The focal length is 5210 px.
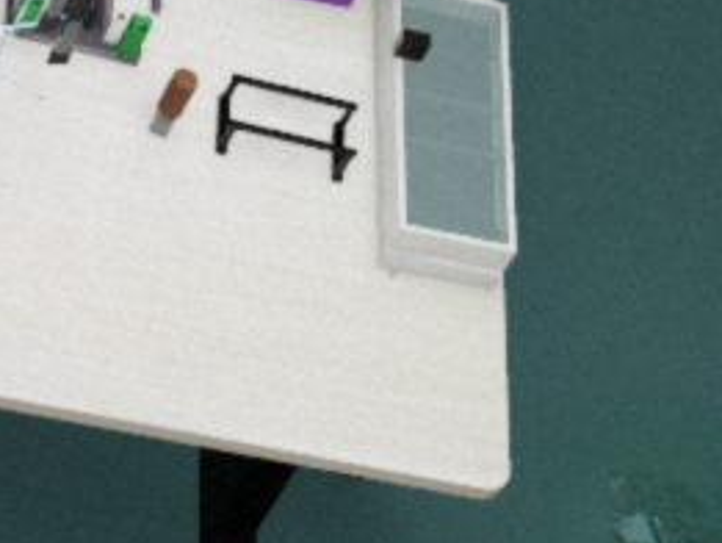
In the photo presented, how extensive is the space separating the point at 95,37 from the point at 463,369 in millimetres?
463

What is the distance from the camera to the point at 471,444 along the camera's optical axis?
4.76m

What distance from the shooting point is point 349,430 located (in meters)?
4.72

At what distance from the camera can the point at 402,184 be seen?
4.83 metres

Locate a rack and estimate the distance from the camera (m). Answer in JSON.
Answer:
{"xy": [225, 137], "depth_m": 4.833}

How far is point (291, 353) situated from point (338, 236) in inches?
5.88

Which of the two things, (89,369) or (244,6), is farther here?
(244,6)

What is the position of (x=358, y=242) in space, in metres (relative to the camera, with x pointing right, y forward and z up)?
(-0.003, 4.849, 0.027)

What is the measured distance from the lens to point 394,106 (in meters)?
4.89

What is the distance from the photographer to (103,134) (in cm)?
481.5

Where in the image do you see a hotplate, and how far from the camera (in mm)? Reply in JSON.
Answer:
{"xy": [463, 200], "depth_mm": 4843}

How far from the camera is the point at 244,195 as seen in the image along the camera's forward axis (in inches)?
190.28

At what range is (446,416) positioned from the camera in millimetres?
4770

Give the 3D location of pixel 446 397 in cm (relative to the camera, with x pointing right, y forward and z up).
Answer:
(7.9, 478.2, -11.6)

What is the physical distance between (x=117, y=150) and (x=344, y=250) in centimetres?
22.9

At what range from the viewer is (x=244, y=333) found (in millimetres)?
4742

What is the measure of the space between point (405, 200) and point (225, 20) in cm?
27.2

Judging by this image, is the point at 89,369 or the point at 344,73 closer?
the point at 89,369
